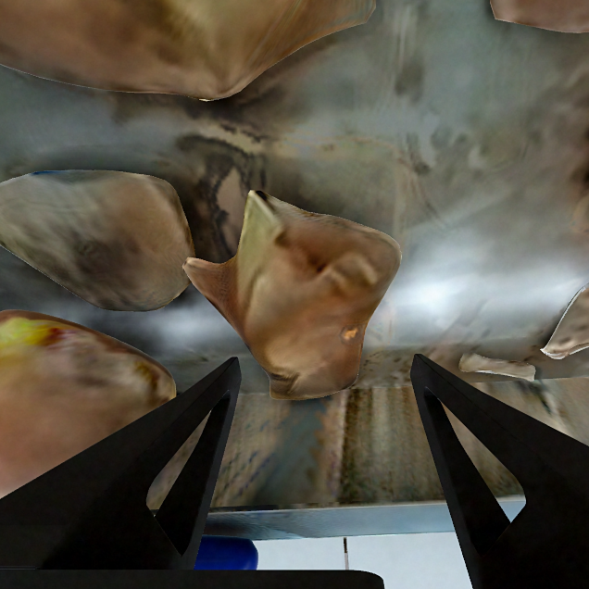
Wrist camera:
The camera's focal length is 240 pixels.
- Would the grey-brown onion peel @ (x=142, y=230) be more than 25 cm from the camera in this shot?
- no
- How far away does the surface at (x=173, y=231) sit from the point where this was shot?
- 10.4 cm
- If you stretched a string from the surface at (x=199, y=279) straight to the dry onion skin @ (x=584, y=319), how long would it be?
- 19.8 cm
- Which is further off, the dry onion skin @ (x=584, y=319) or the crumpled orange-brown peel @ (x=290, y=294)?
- the dry onion skin
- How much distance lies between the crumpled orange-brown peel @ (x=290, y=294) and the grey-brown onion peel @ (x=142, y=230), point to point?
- 6.8 cm
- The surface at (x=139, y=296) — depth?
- 12.3 cm
